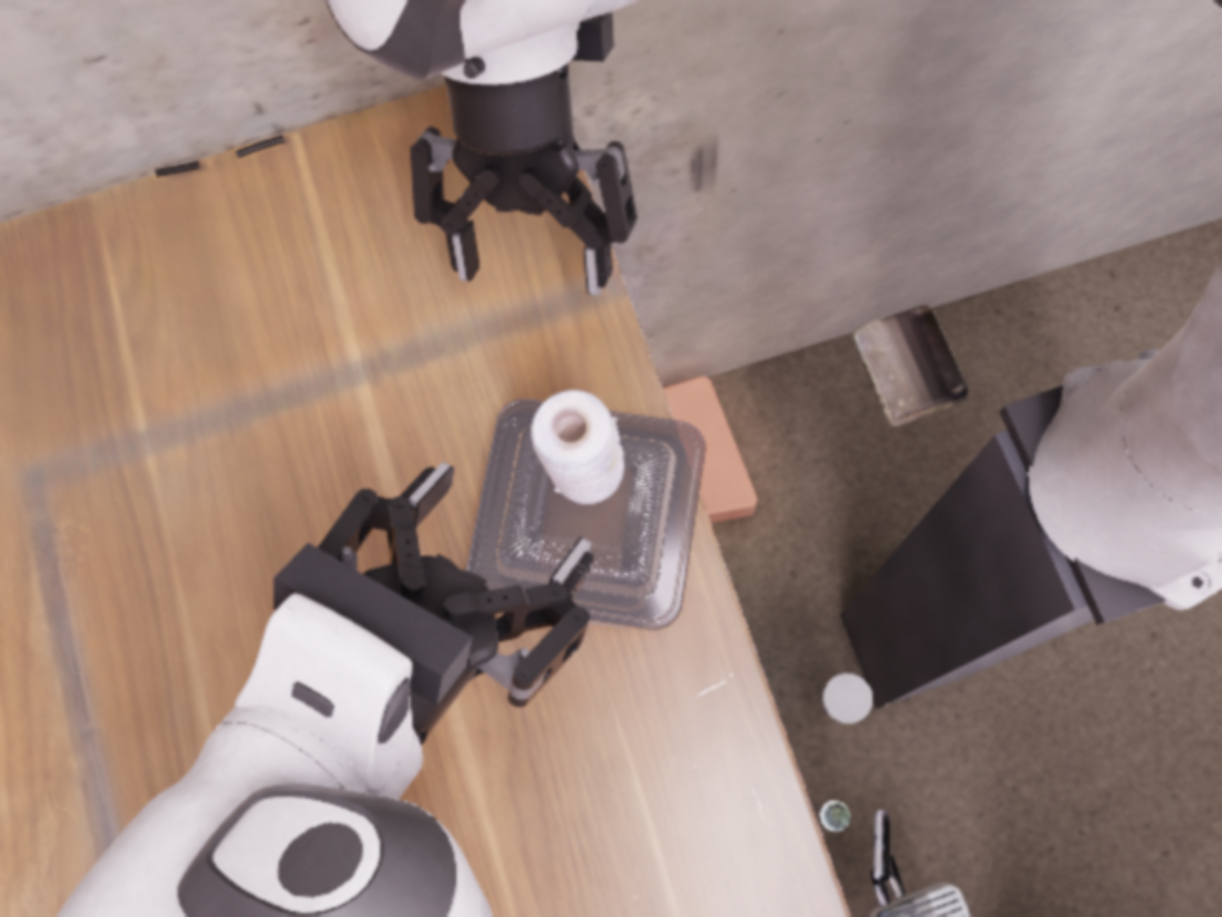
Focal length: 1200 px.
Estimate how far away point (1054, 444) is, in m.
0.854
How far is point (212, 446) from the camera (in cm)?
92.4
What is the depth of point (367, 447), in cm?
91.8
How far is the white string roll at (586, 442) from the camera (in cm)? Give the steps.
Physical span ≈ 5.0 cm
Edges: (542, 465), (616, 428)
Apparent span = √((616 − 542)² + (465 − 428)²) = 83 px
Distance = focal length × physical span / apparent span = 1200 × 5.0 / 83 = 72.3 cm
